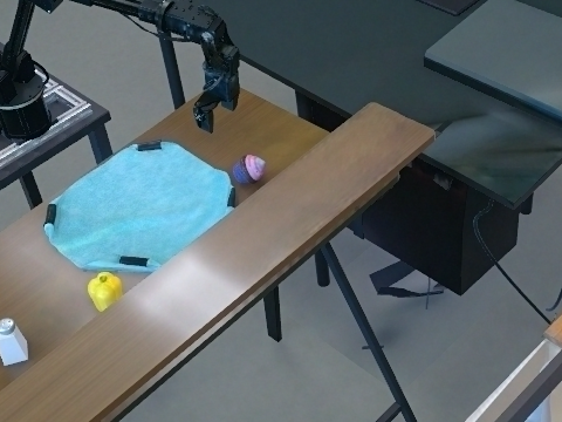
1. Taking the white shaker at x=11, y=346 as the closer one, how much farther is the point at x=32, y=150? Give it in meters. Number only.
0.34
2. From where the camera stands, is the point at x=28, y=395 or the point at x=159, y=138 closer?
point at x=28, y=395
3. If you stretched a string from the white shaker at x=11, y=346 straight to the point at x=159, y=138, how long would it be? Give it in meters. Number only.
0.51
